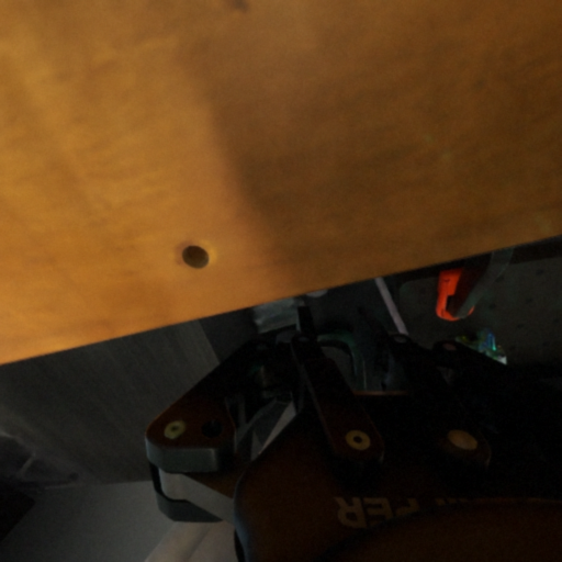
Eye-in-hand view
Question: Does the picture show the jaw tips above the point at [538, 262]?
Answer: No

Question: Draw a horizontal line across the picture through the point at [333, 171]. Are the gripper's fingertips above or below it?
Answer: Below

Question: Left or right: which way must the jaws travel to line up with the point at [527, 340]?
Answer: Right

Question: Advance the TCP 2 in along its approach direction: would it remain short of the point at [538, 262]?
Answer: No

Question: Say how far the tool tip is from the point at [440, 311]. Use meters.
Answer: 0.085 m

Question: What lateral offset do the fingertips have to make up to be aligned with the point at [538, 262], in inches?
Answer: Right: 5.5 in

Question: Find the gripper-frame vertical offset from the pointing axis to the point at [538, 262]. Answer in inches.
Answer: Up: 1.1 in

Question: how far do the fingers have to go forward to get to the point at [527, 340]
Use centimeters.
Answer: 5.0 cm

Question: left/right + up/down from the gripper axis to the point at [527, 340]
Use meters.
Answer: Right: 0.169 m, down: 0.041 m

